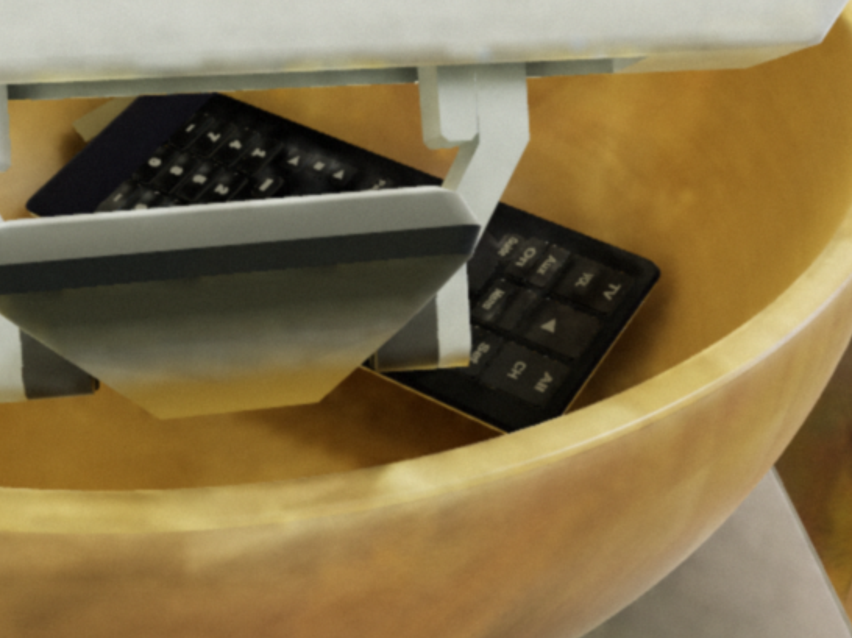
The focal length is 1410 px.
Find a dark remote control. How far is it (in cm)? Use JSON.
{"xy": [234, 267], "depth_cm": 12.7}
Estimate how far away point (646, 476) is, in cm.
19.8
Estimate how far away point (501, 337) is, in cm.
32.7
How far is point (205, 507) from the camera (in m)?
0.17
